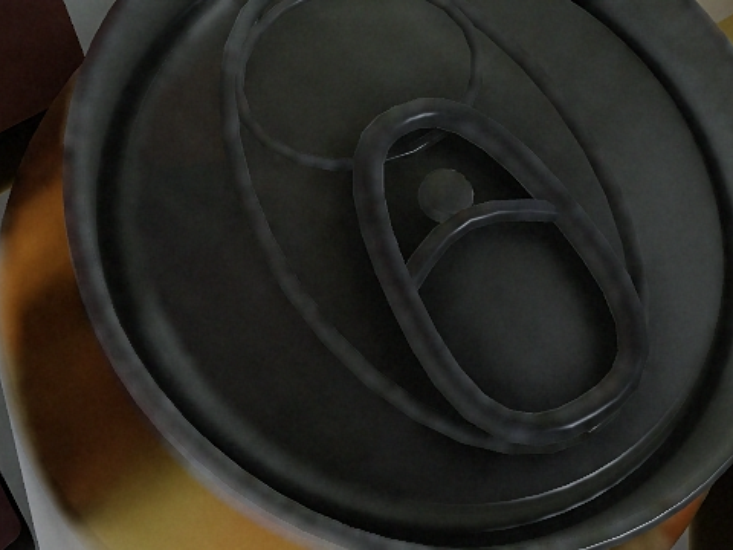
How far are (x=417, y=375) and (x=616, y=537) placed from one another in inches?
0.67

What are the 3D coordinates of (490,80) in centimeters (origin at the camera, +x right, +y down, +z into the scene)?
(1.0, -1.5, 9.2)

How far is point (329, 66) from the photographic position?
0.292ft

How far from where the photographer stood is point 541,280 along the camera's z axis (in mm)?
86

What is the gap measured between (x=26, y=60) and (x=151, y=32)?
0.028 metres

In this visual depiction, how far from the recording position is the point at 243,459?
7.9 centimetres

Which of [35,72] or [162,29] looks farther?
[35,72]

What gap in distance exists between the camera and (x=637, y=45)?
0.324 feet

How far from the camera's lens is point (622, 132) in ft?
0.305

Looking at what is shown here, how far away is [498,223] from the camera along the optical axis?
87 millimetres

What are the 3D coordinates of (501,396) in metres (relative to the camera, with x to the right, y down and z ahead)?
(0.009, 0.008, 0.082)

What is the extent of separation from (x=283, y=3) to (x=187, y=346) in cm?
2.8

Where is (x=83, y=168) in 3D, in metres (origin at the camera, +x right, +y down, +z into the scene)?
(-0.019, -0.007, 0.077)

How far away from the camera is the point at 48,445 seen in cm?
8.7

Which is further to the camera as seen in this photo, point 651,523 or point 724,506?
point 724,506

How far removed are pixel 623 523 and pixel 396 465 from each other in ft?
0.050

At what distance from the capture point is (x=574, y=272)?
3.43 inches

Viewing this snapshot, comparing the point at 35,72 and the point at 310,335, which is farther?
the point at 35,72

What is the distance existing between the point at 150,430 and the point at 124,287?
10mm

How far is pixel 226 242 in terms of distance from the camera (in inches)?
3.23
